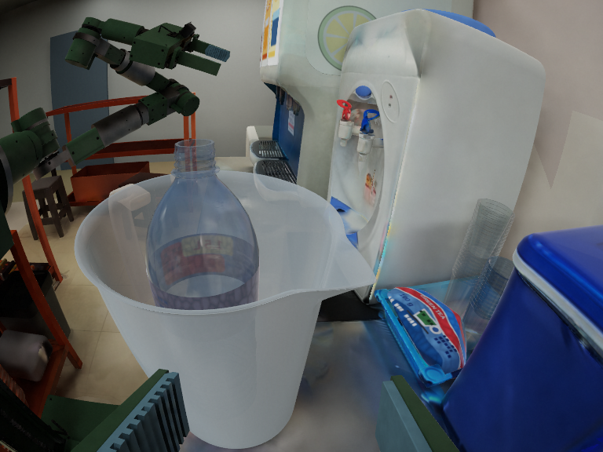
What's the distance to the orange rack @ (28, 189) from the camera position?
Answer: 1180 mm
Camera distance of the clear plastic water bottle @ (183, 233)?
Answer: 177 mm
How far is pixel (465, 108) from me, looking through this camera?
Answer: 361 mm
